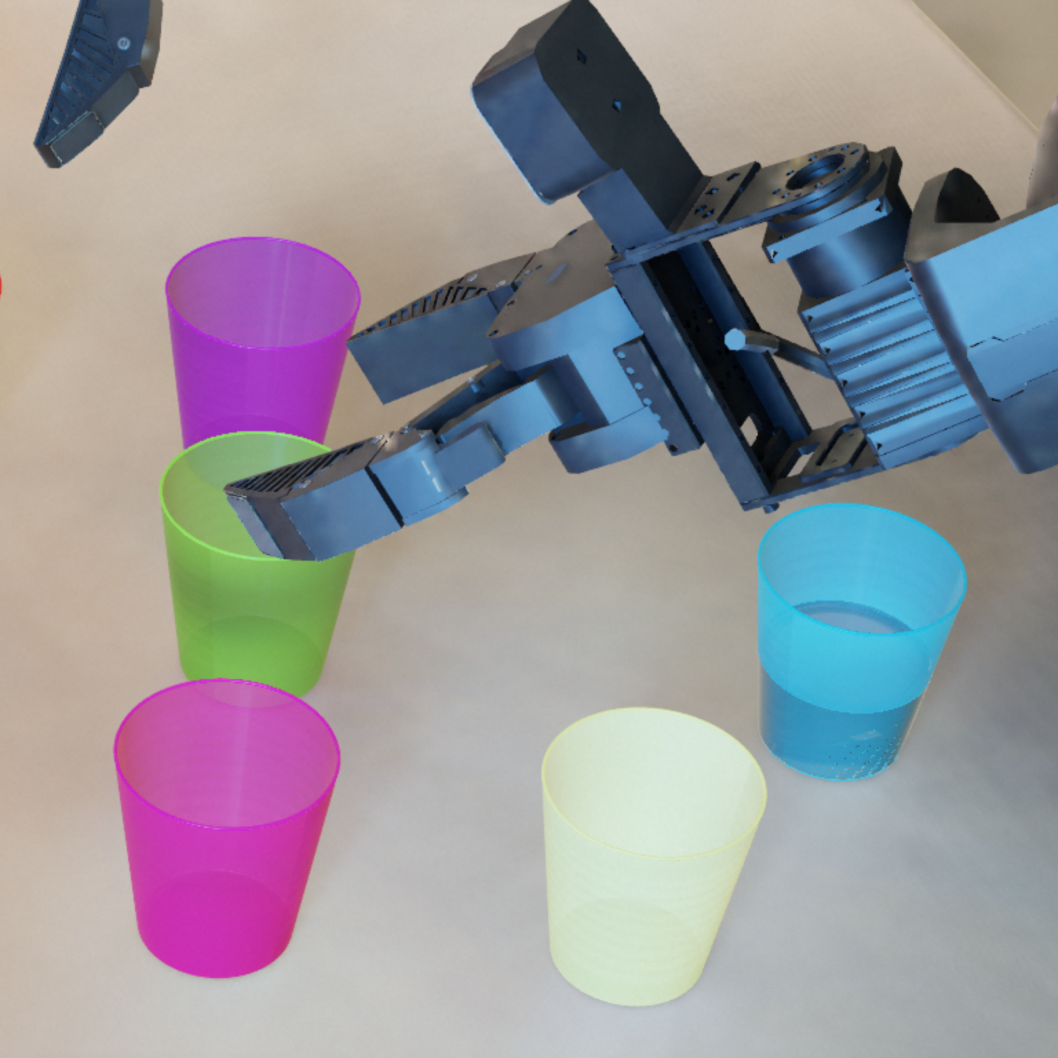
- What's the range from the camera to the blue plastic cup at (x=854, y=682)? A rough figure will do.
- around 1.4 m
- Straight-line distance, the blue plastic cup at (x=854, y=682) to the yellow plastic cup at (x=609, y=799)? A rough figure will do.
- around 0.1 m
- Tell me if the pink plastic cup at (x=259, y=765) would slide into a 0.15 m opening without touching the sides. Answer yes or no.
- yes
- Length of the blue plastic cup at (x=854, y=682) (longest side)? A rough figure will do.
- around 0.1 m
